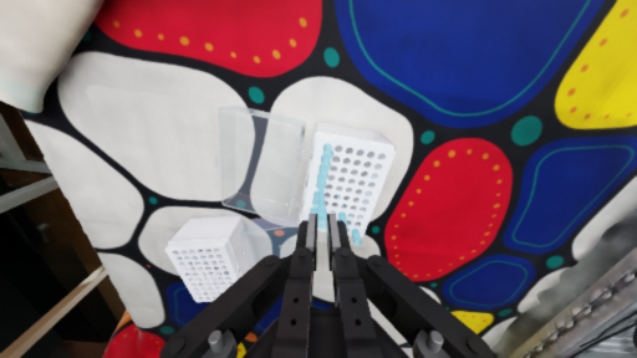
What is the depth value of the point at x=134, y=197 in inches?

~11.3 inches

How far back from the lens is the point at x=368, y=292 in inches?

~4.6 inches

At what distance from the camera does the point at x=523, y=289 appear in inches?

~14.9 inches

